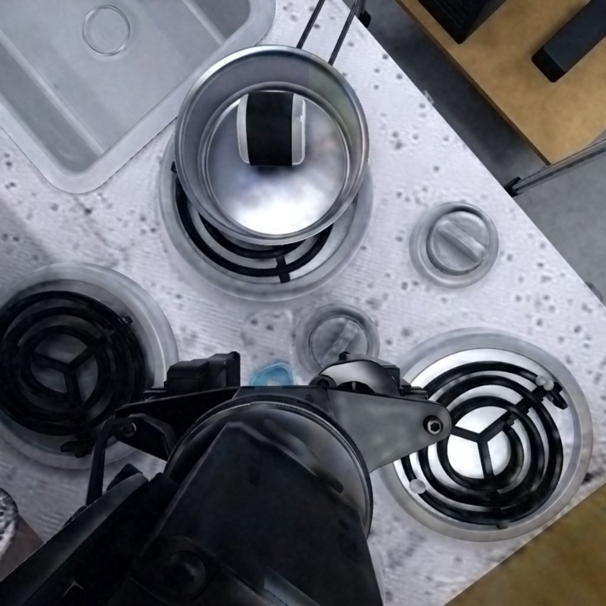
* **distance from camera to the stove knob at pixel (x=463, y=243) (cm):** 20.6
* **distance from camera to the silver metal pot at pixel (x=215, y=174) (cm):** 21.1
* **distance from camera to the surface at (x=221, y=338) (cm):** 23.8
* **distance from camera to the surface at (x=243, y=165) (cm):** 21.0
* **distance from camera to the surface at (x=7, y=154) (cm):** 23.7
